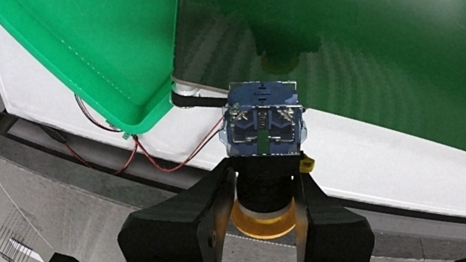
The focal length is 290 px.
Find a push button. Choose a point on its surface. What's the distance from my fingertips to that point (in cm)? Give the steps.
Where the fingertips would meet: at (265, 174), depth ≈ 15.1 cm
Push button: at (267, 139), depth ≈ 11.5 cm
Forward = object depth - fingertip depth = 11.5 - 15.1 = -3.6 cm
Right of the fingertips ≈ 0.2 cm
Down from the fingertips ≈ -1.9 cm
Distance = √(forward² + right² + down²) = √((-3.6)² + 0.2² + (-1.9)²) = 4.1 cm
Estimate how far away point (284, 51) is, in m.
0.18
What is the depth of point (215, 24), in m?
0.17
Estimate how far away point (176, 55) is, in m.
0.19
